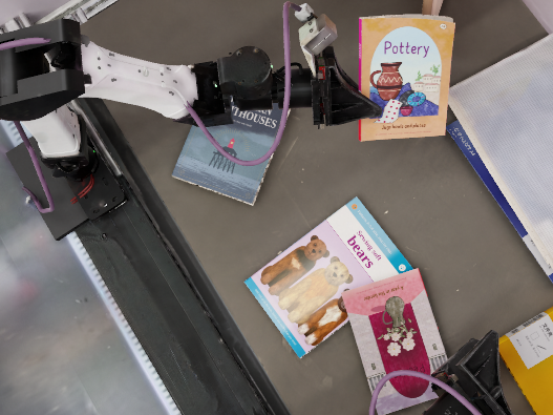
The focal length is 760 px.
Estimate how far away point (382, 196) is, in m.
1.249
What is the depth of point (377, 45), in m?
1.051
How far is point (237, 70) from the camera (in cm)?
98.9
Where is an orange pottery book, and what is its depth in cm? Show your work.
Position in the image: (409, 78)
Opposite edges: (358, 78), (450, 78)
Size in the image = 450 − 358 = 92 px
Real size ≈ 13.3 cm
Distance from the camera = focal length × real size / size in the image = 760 × 13.3 / 92 = 109.9 cm
